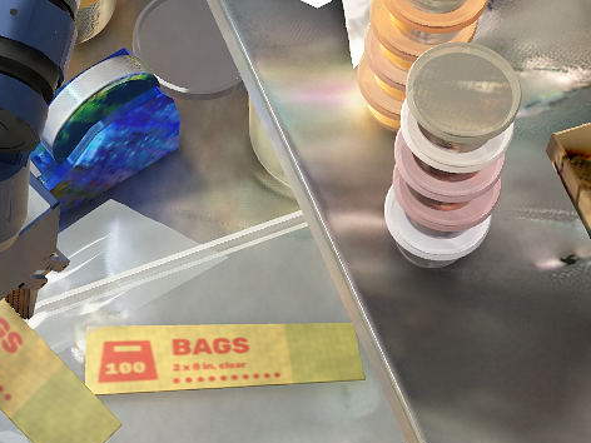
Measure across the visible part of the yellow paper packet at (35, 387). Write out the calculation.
True size ≈ 5.2 cm
Endpoints: (6, 416), (63, 361)
Size in the image = sqrt((63 - 6)^2 + (416 - 361)^2) = 79 px
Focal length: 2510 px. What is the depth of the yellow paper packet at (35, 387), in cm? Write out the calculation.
Distance from the camera = focal length * true size / size in the image = 2510 * 5.2 / 79 = 165.2 cm
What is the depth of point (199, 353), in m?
1.746
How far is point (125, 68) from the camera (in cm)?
174.0
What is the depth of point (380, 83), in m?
1.441
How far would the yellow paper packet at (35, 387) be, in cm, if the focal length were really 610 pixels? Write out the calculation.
Distance from the camera = focal length * true size / size in the image = 610 * 5.2 / 79 = 40.2 cm
